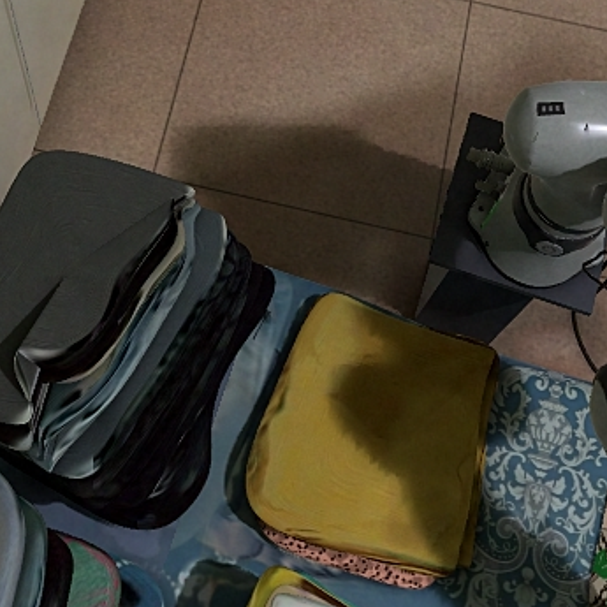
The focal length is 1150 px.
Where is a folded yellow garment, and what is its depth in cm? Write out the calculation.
Position in the image: (352, 444)
Edges: (345, 552), (420, 327)
Span in pixels = sqrt((420 - 345)^2 + (552 - 327)^2) = 237 px
True span ≈ 29.6 cm
Distance from the camera = focal length * true span / span in pixels = 1150 * 29.6 / 237 = 143.6 cm
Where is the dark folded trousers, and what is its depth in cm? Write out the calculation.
Position in the image: (115, 419)
Edges: (79, 478), (225, 222)
Span in pixels = sqrt((225 - 79)^2 + (478 - 222)^2) = 295 px
True span ≈ 34.1 cm
Distance from the camera = focal length * true span / span in pixels = 1150 * 34.1 / 295 = 132.9 cm
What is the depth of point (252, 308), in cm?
144.6
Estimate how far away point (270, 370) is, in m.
1.491
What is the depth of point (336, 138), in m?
2.106
